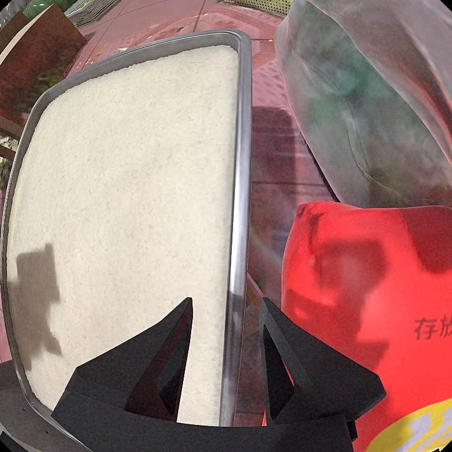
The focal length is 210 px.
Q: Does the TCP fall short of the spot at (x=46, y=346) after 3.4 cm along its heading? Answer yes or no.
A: No.
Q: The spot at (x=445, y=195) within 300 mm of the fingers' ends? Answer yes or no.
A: Yes.
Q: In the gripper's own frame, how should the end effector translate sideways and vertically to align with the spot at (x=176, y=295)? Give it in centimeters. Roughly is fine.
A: It's 4 cm left and 4 cm down.
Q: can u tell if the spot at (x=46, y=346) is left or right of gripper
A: Left, that's it.
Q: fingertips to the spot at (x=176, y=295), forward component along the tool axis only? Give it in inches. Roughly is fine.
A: 2 in along the approach axis.
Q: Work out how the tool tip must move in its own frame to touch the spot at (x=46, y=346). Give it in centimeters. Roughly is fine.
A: The hand-frame displacement from the fingertips to the spot at (x=46, y=346) is 26 cm left, 15 cm down and 2 cm forward.
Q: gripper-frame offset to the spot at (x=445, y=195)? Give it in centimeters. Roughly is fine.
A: Move 19 cm right, 6 cm up and 4 cm forward.
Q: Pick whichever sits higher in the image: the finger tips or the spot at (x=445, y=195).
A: In the image, the spot at (x=445, y=195) appears higher than the finger tips.
